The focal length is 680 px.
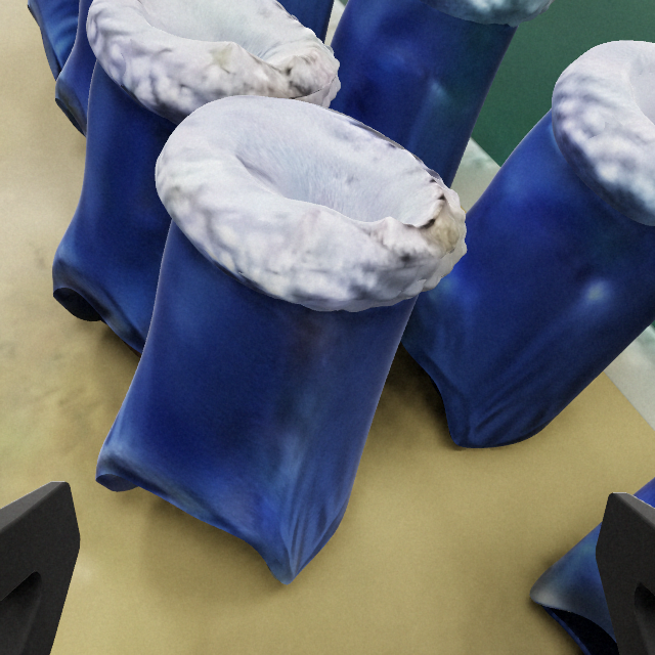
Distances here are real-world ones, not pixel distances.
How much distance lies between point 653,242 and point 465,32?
128 mm

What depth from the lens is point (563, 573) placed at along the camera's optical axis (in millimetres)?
244

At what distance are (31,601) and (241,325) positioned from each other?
0.093 m

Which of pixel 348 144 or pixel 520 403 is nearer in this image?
pixel 348 144

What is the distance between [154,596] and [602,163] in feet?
0.738

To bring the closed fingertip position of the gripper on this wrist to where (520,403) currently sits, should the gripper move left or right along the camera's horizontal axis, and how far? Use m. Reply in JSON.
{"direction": "right", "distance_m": 0.077}

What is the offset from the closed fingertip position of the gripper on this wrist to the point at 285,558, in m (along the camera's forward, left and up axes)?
(0.123, 0.017, -0.049)

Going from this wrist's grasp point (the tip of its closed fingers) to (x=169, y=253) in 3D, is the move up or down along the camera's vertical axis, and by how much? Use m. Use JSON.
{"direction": "up", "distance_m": 0.053}

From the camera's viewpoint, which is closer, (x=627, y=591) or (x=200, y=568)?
(x=627, y=591)

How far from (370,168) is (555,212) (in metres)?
0.060

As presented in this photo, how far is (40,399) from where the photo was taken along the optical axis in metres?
0.324

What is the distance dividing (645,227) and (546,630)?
16.1cm

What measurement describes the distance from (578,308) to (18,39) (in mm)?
483

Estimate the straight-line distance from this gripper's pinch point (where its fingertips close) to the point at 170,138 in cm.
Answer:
11.8

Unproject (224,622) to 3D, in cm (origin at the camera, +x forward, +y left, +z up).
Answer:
(26.4, 4.0, -11.4)

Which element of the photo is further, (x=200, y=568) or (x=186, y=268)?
(x=200, y=568)

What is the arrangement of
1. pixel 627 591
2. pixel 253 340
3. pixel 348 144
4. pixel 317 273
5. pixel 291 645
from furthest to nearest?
1. pixel 291 645
2. pixel 348 144
3. pixel 253 340
4. pixel 317 273
5. pixel 627 591

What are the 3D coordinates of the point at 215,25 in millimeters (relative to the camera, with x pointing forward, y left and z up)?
(255, 42, 113)

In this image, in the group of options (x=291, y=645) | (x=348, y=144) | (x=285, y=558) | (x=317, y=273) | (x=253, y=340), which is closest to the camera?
(x=317, y=273)

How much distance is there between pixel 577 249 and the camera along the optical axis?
0.706 ft

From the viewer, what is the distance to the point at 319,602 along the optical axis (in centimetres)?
26.9

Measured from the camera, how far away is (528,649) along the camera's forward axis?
0.260 m

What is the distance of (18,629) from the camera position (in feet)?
0.327

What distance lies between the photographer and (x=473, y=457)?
30.9 centimetres

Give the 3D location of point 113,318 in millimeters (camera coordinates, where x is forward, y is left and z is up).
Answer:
(279, 88, 4)

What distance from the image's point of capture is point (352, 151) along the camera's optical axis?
214mm

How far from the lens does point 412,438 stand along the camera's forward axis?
31.4cm
